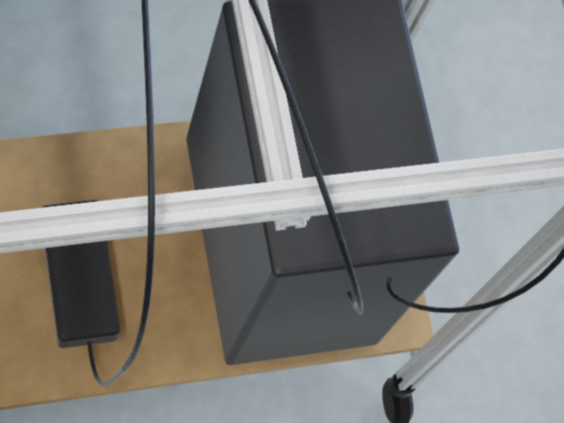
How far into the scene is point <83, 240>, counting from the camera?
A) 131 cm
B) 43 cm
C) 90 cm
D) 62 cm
C) 90 cm

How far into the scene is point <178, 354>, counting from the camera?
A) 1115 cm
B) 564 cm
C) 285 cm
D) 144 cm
D) 144 cm

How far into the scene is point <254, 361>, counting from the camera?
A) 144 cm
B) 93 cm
A) 144 cm

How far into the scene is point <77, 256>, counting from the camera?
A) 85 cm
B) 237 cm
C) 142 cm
C) 142 cm

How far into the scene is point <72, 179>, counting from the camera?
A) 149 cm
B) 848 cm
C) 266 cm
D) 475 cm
A) 149 cm

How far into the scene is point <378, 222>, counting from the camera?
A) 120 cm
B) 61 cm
A) 120 cm

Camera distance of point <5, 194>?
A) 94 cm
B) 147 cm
B) 147 cm

